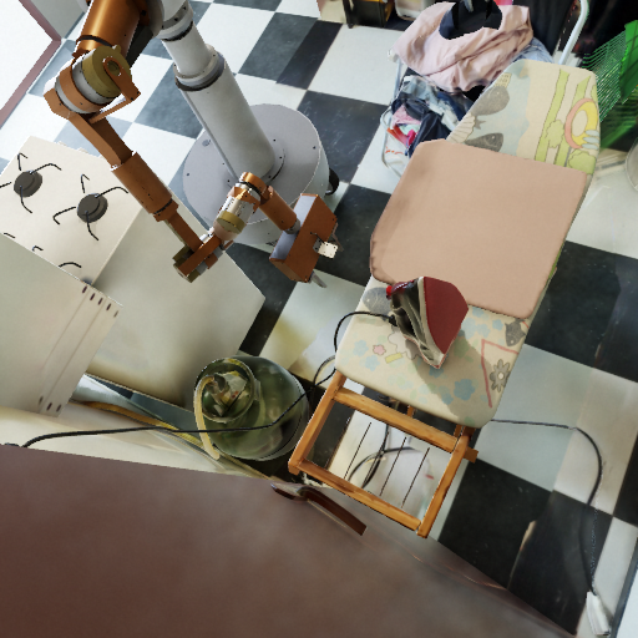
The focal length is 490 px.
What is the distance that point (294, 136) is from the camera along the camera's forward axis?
70.68 inches

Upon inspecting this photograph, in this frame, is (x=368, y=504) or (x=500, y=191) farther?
(x=500, y=191)

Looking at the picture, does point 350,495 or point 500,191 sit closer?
point 350,495

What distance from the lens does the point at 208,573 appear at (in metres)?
0.299

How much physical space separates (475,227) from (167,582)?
93.5cm

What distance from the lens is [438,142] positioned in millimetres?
1126

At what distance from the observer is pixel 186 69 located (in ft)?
4.454

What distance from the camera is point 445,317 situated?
807 mm

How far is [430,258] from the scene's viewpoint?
1.030 metres

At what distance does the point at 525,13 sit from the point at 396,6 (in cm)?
102.8

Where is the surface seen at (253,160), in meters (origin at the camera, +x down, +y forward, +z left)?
(-0.547, 1.676, 0.225)

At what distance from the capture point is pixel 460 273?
1002 millimetres

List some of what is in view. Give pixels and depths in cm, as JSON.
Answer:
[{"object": "green rake", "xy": [627, 59], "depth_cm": 165.7}, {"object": "pink cloth", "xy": [490, 244], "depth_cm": 100.8}, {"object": "small dark navy cloth", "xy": [487, 16], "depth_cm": 106.6}]

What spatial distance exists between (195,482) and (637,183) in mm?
1911

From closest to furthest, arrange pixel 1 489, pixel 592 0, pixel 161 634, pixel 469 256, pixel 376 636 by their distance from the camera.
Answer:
pixel 161 634 < pixel 1 489 < pixel 376 636 < pixel 469 256 < pixel 592 0

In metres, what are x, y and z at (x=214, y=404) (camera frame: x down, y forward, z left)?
(0.261, 1.489, 0.318)

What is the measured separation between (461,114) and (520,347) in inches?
36.65

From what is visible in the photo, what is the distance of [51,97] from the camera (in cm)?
87.6
